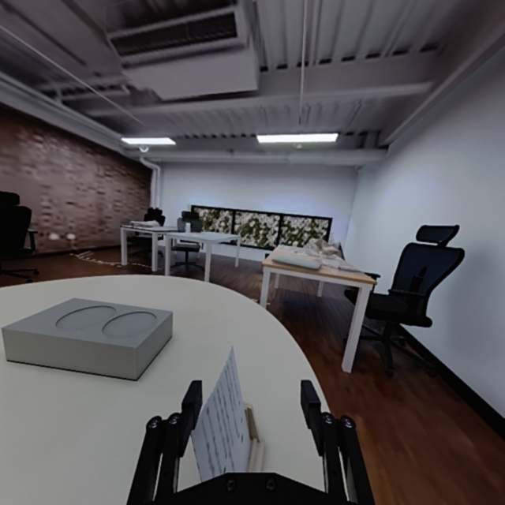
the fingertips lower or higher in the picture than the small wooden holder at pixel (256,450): higher
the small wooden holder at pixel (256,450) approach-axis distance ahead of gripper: 8.3 cm
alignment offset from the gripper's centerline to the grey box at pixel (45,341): left by 35.7 cm, down by 6.6 cm
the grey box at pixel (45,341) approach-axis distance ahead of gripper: 16.7 cm
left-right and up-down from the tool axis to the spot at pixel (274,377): right by 4.5 cm, down by 16.1 cm
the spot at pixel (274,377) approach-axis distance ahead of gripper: 19.9 cm
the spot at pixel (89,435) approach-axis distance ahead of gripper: 8.8 cm
